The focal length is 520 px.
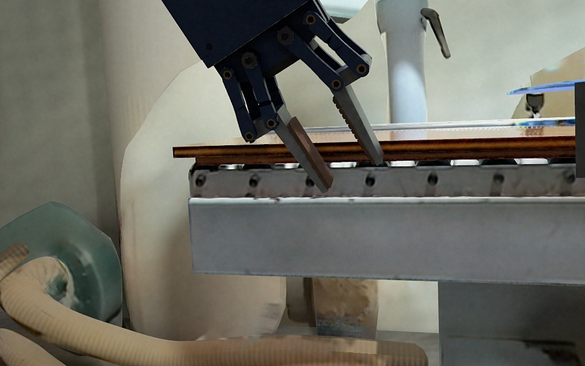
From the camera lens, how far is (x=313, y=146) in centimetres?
37.3

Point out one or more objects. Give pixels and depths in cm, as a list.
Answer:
- brown wood panel (523,134): 37.8 cm

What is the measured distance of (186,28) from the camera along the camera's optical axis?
13.02 inches

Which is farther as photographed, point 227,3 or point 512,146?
point 512,146

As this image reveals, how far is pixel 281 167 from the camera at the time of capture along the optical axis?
1.478ft

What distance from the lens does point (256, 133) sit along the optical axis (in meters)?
0.356

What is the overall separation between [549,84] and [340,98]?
26.2 cm

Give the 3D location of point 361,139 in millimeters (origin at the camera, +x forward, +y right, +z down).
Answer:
(346, 46, -29)

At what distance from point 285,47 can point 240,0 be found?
1.53 inches

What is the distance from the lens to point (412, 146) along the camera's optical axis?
36.9 centimetres

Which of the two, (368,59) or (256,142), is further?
(256,142)

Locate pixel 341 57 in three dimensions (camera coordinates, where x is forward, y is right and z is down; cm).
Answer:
(32.3, 3.1, -7.8)

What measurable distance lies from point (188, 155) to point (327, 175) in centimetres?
11.5

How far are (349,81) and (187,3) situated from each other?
0.112m

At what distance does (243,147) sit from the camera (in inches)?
15.71

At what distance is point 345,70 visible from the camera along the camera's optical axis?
33.1 cm

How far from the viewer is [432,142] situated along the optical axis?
36.6 centimetres

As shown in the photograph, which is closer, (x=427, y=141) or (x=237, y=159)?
(x=427, y=141)
